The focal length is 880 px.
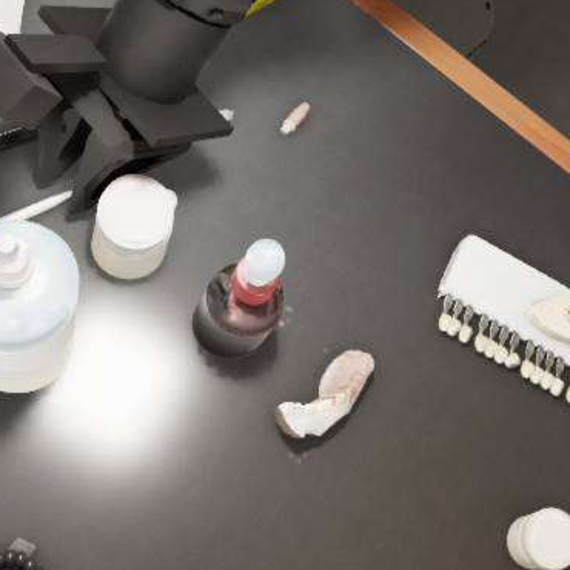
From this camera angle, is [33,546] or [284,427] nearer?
[33,546]

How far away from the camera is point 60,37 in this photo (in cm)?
42.5

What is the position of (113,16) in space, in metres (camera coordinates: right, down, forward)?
(-0.088, -0.138, 0.449)

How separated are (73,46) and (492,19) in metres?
0.93

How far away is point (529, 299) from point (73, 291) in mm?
319

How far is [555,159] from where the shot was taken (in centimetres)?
64.4

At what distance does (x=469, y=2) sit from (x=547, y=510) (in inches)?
33.41

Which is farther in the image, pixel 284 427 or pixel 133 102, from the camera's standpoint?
pixel 284 427

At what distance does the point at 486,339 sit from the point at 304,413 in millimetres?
141

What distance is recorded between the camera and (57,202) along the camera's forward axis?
538 mm

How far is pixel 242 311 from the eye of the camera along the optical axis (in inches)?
18.63

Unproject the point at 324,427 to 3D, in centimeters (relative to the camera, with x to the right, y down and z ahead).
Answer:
(2.3, 8.4, 52.1)

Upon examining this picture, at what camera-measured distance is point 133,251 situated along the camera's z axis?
19.42 inches

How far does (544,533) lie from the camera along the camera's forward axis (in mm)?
525

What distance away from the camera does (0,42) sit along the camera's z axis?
398 mm

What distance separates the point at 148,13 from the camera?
432 mm
